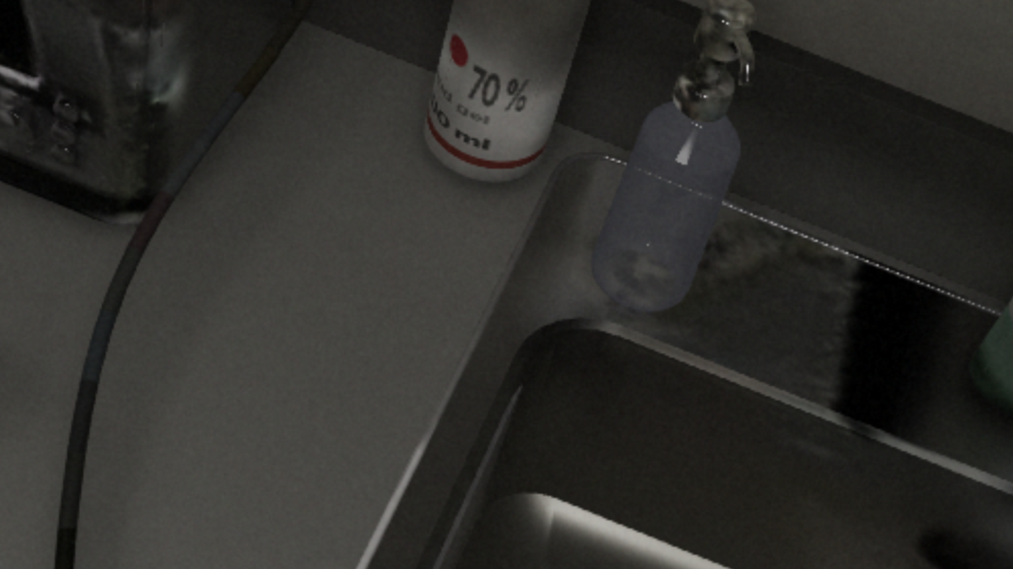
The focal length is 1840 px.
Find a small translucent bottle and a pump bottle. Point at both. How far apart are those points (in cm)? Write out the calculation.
Small translucent bottle: pixel (660, 171), depth ~ 96.1 cm
Pump bottle: pixel (505, 129), depth ~ 104.1 cm
Offset across the image ~ 9.1 cm
Depth offset = 104.1 - 96.1 = 8.0 cm
Total distance = sqrt(offset across the image**2 + depth offset**2) = sqrt(9.1**2 + 8.0**2) = 12.1 cm
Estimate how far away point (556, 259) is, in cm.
105.0
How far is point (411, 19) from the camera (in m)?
1.10
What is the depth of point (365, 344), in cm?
97.8
